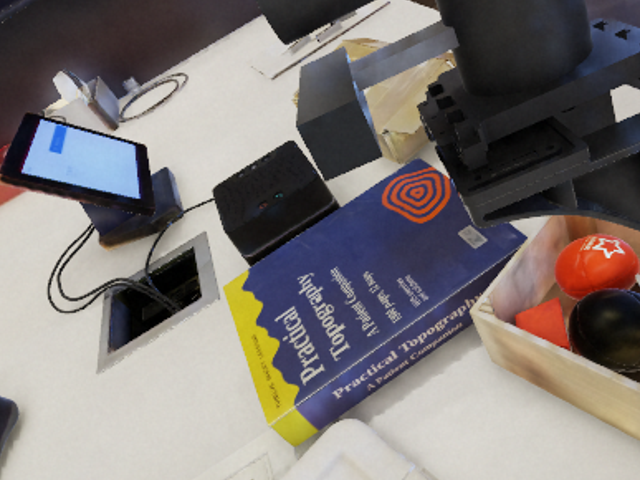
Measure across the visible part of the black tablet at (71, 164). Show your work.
Actual span ≈ 24.0 cm
Opposite edges: (16, 130), (167, 223)
Span in the image = √((167 − 16)² + (223 − 130)²) = 177 px
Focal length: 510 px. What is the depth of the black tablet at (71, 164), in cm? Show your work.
Distance from the camera = focal length × actual span / span in the image = 510 × 24.0 / 177 = 69.2 cm
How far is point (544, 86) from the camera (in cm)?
20.4
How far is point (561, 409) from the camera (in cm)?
33.9
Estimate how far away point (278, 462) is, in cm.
39.3
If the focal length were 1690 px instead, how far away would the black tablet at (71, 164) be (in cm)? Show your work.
Distance from the camera = focal length × actual span / span in the image = 1690 × 24.0 / 177 = 229.2 cm
